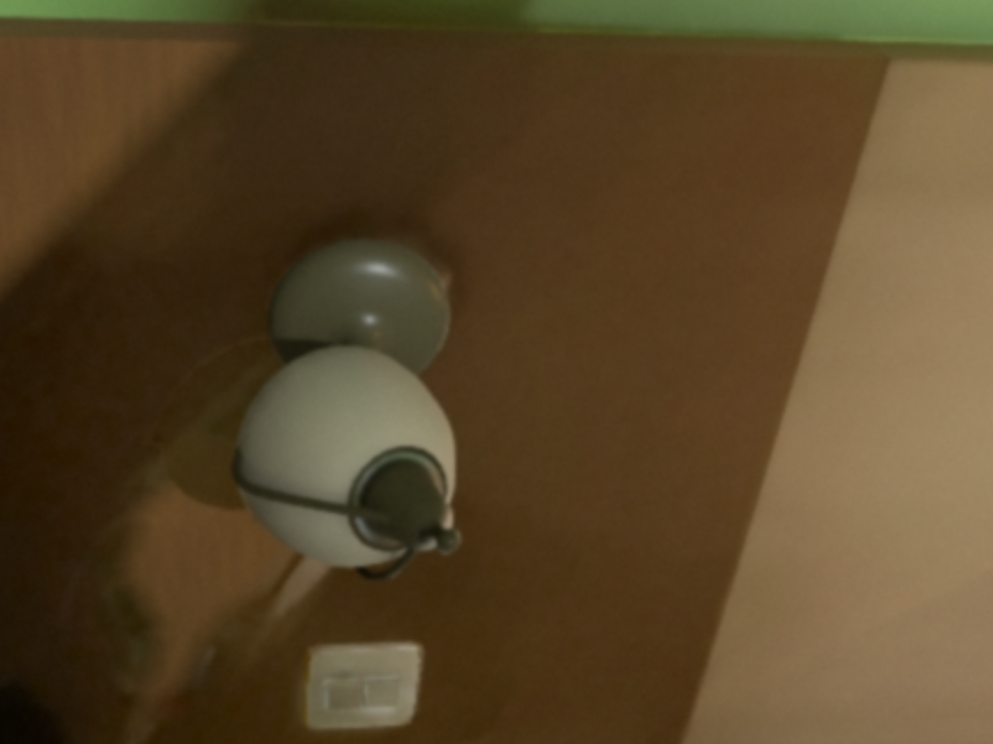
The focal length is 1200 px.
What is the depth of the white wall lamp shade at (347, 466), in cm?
60.3
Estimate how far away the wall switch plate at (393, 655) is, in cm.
88.2
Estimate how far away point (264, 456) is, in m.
0.588
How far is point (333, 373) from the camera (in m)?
0.598
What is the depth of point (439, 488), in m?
0.580
